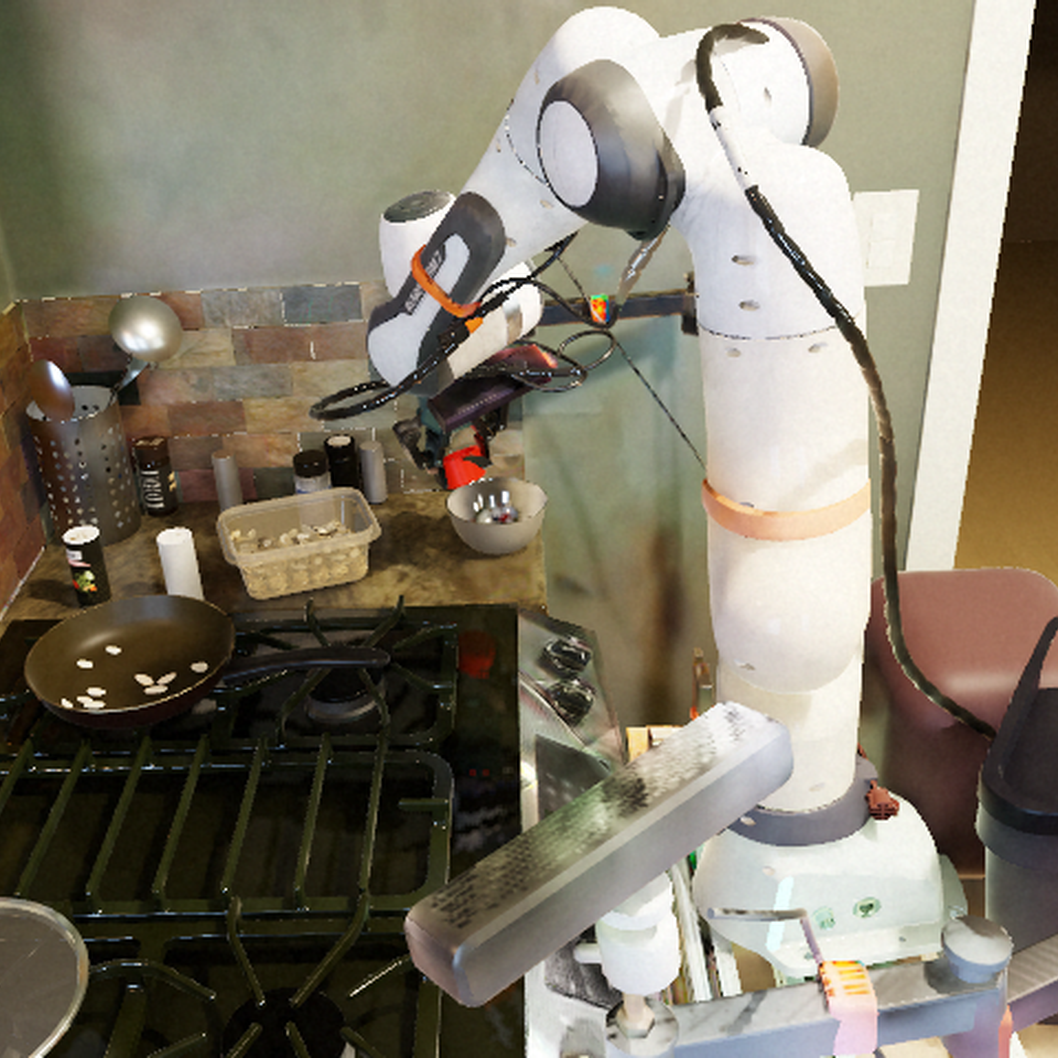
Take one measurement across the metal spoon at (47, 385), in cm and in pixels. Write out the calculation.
Real size ≈ 7.8 cm
Edges: (35, 361), (65, 420)
Size in the image = √((65 - 35)² + (420 - 361)²) = 66 px
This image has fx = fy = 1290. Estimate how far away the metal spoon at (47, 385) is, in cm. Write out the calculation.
Depth = focal length · real size / size in the image = 1290 · 7.8 / 66 = 152.5 cm
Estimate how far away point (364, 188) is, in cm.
154.5
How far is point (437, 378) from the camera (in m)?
1.184
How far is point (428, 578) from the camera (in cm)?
152.9
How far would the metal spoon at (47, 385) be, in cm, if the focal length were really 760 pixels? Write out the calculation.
Depth = focal length · real size / size in the image = 760 · 7.8 / 66 = 89.8 cm
